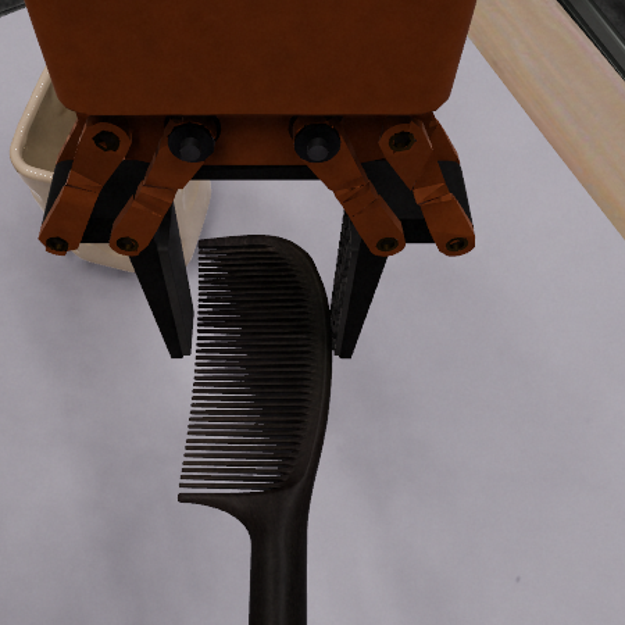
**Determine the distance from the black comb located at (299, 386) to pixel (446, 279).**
Around 22.5cm.

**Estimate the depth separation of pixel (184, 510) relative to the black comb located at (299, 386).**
Around 13.6cm.

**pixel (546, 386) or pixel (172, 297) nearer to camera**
Pixel (172, 297).

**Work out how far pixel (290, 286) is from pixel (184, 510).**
Around 18.7cm.

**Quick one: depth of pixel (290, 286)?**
Around 25.0cm.

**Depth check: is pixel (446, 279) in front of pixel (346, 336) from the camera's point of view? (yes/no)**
No.

